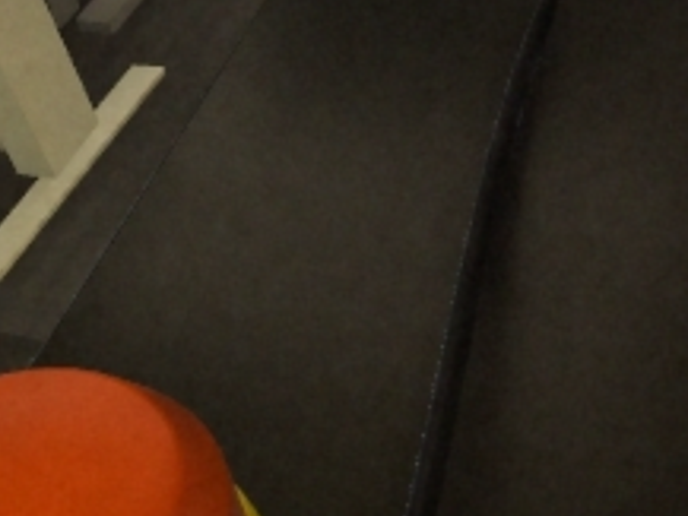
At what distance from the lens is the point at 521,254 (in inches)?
12.93

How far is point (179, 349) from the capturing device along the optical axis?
329 mm

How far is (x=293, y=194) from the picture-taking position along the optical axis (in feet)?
1.185

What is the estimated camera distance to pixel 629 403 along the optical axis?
0.291 m

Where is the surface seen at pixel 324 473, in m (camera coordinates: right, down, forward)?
(-0.004, 0.045, 0.294)

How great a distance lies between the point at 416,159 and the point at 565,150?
0.038m

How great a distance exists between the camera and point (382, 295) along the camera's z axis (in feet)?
1.077

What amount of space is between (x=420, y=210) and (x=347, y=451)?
0.074 metres

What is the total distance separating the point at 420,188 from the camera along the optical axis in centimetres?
35.3

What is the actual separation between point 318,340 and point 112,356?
5.0 cm

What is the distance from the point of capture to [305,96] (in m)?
0.390

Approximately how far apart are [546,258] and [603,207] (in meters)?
0.021

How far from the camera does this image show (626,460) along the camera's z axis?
0.920 ft

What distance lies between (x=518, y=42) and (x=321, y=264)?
0.093 metres

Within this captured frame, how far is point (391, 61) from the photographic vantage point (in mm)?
394

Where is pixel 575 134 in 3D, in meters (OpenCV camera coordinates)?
(0.058, -0.031, 0.355)

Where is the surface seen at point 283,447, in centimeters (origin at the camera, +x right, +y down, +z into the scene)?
(-1.3, 4.1, 30.1)
